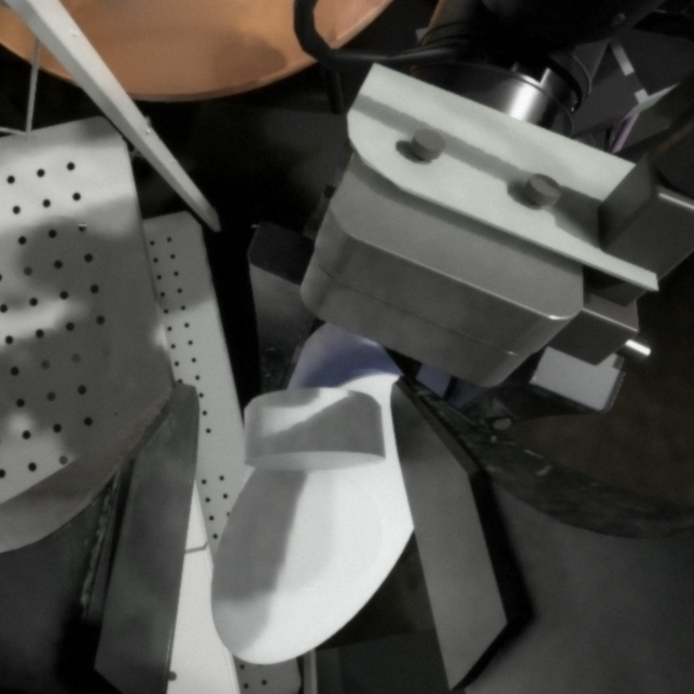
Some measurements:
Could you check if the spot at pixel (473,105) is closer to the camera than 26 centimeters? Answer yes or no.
Yes
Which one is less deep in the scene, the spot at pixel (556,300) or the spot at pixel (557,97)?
The spot at pixel (556,300)
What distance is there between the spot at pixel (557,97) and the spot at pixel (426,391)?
About 10.3 centimeters
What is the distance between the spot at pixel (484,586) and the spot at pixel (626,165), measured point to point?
About 8.0 centimeters
